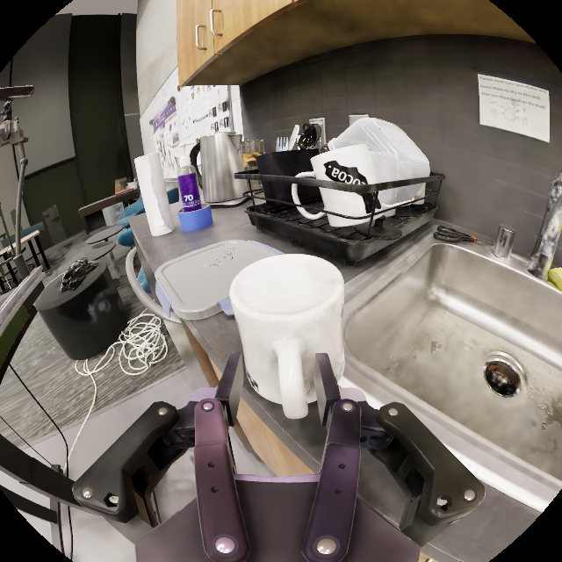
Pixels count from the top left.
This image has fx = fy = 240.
range to the pouf located at (98, 327): 126.1 cm
depth at the white mug located at (285, 288): 15.2 cm
nearer to lens (the black dish rack located at (360, 188) / the purple bottle located at (191, 183)): the black dish rack
